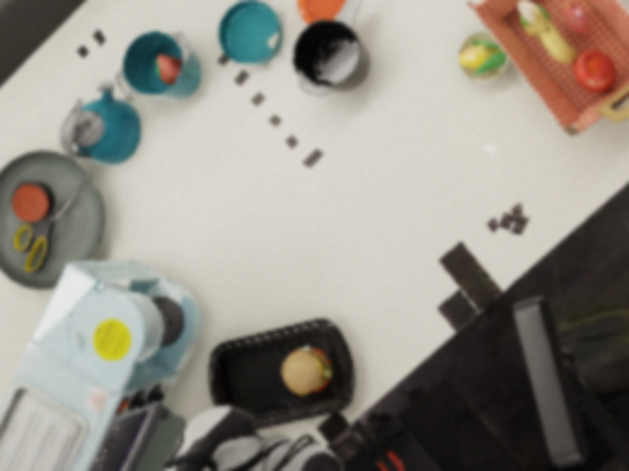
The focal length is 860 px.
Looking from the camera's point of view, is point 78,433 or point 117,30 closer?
point 78,433

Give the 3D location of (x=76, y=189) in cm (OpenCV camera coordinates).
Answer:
(-43.2, -8.8, 162.9)

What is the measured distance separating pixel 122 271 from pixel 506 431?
1.112 m

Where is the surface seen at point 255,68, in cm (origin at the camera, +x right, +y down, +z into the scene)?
(-10.4, -29.6, 151.8)

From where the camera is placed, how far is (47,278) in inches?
64.90

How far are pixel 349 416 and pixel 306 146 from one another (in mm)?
463

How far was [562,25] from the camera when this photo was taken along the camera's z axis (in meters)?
1.329

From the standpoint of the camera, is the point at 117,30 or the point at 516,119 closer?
the point at 516,119

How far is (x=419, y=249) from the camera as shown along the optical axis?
1.422 meters

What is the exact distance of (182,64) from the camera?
147.6 cm

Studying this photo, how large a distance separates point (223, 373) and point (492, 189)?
559 millimetres

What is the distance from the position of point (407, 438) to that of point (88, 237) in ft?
2.238

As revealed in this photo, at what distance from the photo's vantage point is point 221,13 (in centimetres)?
153.9

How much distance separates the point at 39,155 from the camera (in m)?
1.638

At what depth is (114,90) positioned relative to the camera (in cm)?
161.2

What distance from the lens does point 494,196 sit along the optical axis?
1.378 metres
